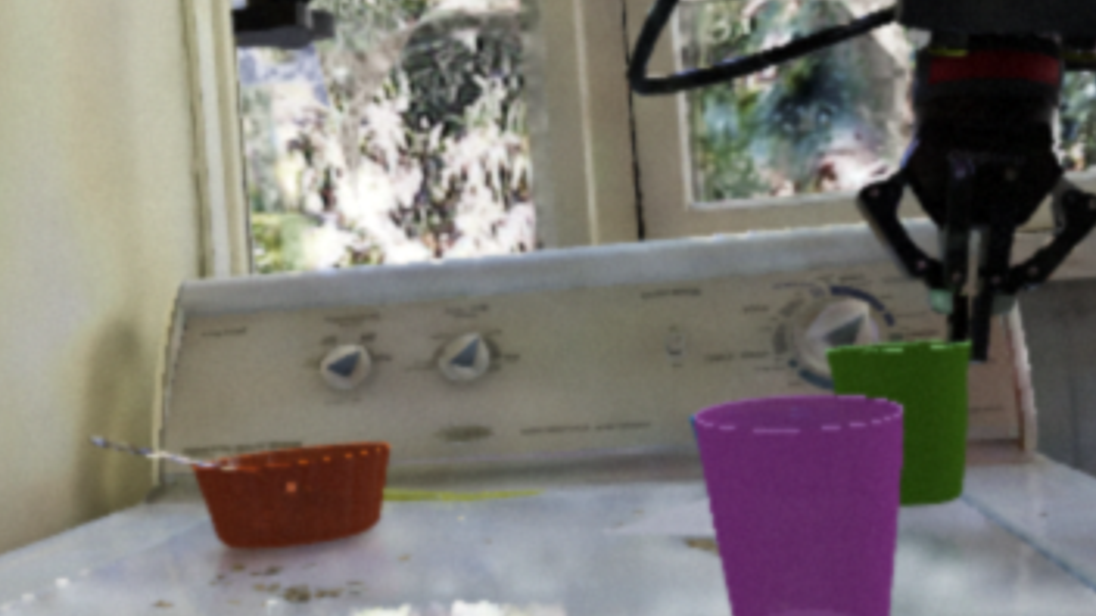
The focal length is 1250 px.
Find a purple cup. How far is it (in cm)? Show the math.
Location: (783, 580)
Edges: (713, 524), (895, 524)
Span in pixels = 895 - 713 = 182 px
Actual span ≈ 6.4 cm
Depth = focal length · actual span / span in pixels = 1250 · 6.4 / 182 = 44.0 cm
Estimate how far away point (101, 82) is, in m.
1.107
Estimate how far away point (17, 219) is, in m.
0.950
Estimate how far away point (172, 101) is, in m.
1.263
